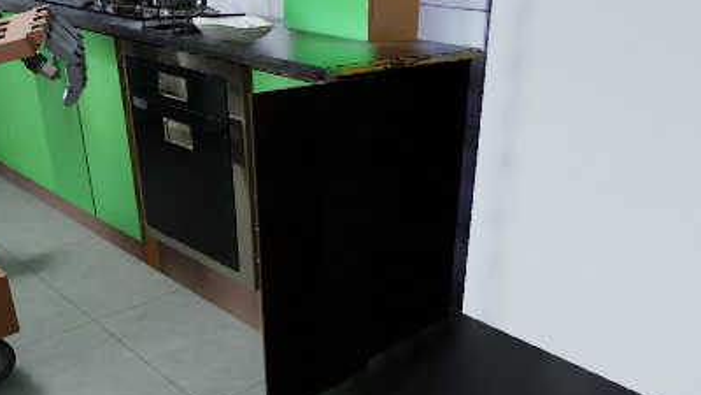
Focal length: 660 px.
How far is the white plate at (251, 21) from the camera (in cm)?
165.5
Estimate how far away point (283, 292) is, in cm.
149.5
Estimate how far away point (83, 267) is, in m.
2.31
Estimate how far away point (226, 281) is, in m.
2.02
